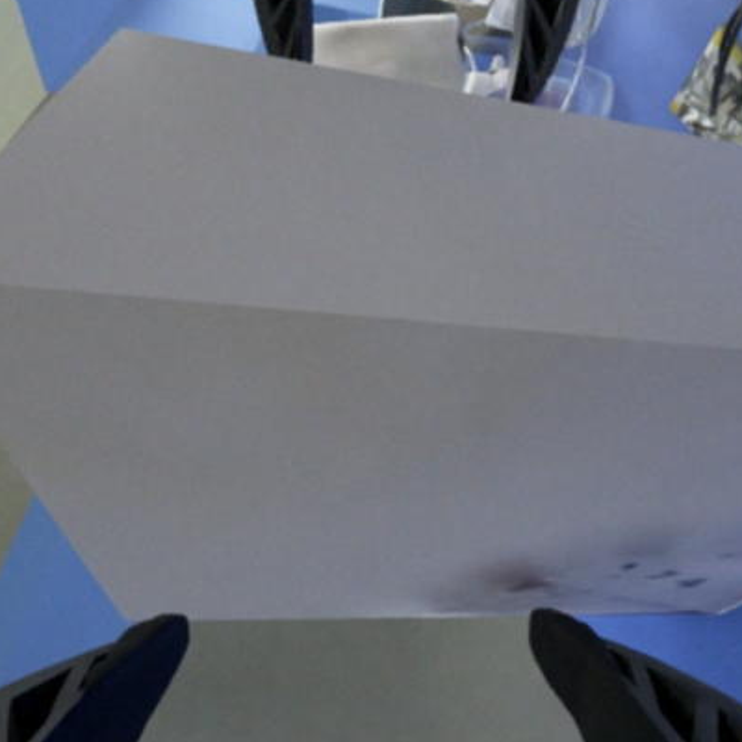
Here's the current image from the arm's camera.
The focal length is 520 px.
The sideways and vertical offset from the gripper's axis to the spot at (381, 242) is 0.2 inches to the right and 3.5 inches up.
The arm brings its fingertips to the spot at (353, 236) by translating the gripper 0.1 inches to the left, 3.6 inches up and 0.5 inches forward.
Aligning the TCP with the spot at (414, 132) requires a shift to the right.
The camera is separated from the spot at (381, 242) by 4.4 inches.
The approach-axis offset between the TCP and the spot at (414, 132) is 2.2 inches.
